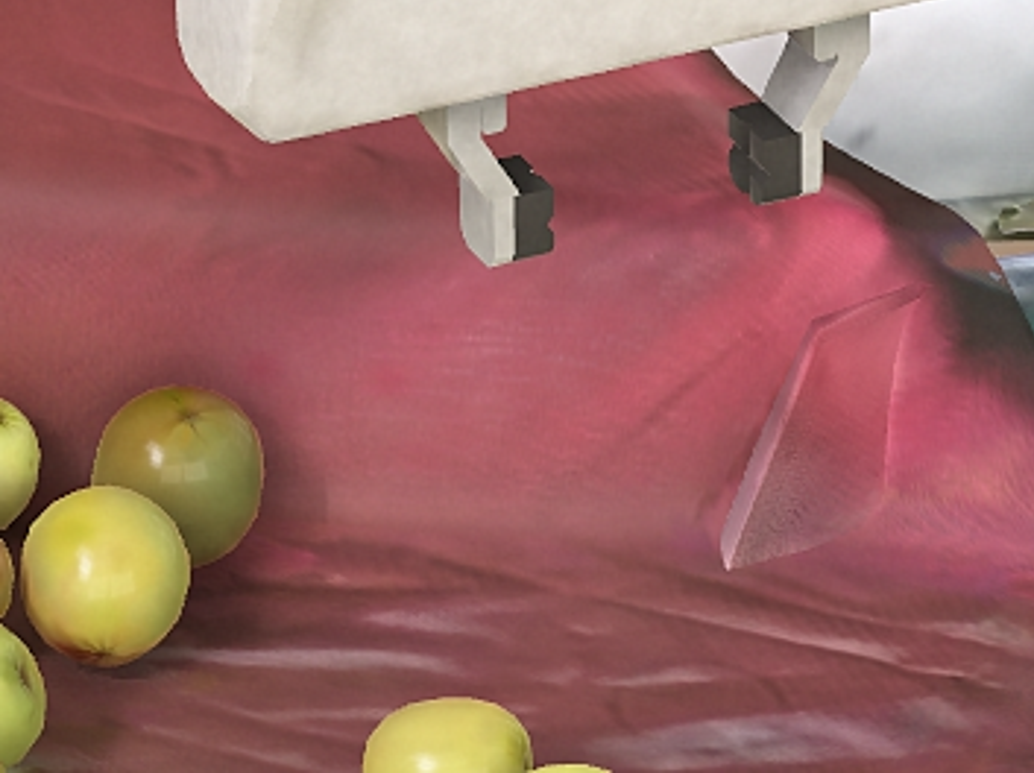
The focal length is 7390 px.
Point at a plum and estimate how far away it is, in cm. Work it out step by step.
Pixel: (101, 584)
Opposite edges: (105, 486), (105, 666)
Apparent size = 666 − 486 = 180 px
Actual size ≈ 4.0 cm
Depth = focal length × actual size ÷ apparent size = 7390 × 4.0 ÷ 180 = 164.2 cm
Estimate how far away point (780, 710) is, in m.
1.673
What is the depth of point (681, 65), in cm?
177.6
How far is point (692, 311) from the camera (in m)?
1.696
